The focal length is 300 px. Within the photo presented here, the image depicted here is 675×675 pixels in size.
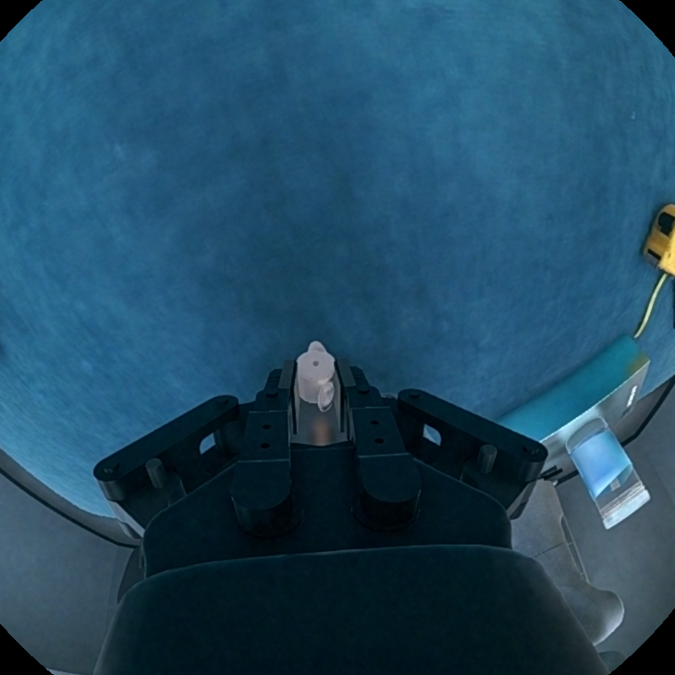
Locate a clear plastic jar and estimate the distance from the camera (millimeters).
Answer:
(593,442), 217 millimeters

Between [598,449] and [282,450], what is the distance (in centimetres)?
31.8

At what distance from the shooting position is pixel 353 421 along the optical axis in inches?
3.29

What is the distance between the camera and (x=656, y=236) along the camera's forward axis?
146 mm

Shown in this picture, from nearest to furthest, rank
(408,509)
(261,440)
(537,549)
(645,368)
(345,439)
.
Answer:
(408,509) < (261,440) < (345,439) < (645,368) < (537,549)

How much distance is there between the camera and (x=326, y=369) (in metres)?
0.142

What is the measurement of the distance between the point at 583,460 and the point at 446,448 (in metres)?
0.266

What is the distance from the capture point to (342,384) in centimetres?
12.2

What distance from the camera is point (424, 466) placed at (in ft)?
0.236

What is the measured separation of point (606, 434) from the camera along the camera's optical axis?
21.3 centimetres

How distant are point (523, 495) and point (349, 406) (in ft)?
0.210

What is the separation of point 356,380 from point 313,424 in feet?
0.156

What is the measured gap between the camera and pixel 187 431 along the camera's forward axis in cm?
8.3

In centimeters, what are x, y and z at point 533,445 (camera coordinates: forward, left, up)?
(7.1, -5.6, -3.1)

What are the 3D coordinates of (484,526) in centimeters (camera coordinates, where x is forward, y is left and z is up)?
(5.0, -3.1, -4.0)

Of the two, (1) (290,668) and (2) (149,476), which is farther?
(2) (149,476)

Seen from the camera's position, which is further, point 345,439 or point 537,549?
point 537,549

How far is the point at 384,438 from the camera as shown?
0.246ft
